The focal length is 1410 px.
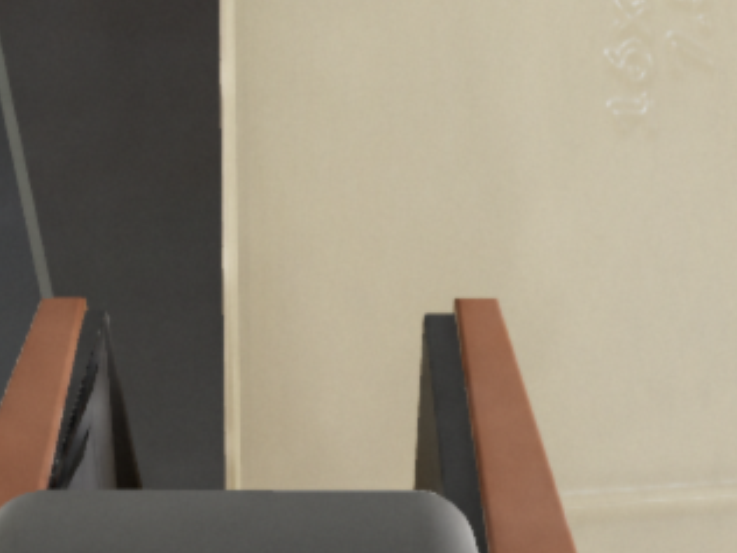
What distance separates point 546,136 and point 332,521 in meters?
0.170

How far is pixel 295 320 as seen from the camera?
206 millimetres

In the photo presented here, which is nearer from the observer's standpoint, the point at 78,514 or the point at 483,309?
the point at 78,514

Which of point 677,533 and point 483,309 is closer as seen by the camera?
point 483,309

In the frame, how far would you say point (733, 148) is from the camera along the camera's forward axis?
0.247 m

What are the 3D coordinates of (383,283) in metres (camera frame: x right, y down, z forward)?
(0.002, 0.001, 0.214)

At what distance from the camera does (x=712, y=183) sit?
0.244 meters

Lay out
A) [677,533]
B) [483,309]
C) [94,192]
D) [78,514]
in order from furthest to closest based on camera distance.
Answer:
[94,192], [677,533], [483,309], [78,514]

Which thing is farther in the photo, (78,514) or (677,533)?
(677,533)

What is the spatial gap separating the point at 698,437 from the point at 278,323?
79 mm

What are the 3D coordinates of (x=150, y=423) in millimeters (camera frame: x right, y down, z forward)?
(-92, 62, 595)

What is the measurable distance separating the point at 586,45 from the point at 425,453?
11.7 cm

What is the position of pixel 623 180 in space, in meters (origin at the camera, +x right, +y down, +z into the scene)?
(0.042, -0.016, 0.236)

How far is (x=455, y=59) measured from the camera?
22.2 cm

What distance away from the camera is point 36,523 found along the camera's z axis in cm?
6.4

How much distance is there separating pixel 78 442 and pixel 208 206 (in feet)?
1.629

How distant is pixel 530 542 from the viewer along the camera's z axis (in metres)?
0.112

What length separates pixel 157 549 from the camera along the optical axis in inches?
2.43

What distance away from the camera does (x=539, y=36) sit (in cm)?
23.0

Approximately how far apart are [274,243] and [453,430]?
0.286ft

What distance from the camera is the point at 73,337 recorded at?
131 mm

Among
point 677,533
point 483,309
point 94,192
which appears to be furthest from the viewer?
point 94,192

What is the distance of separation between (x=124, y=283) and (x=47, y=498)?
533 millimetres
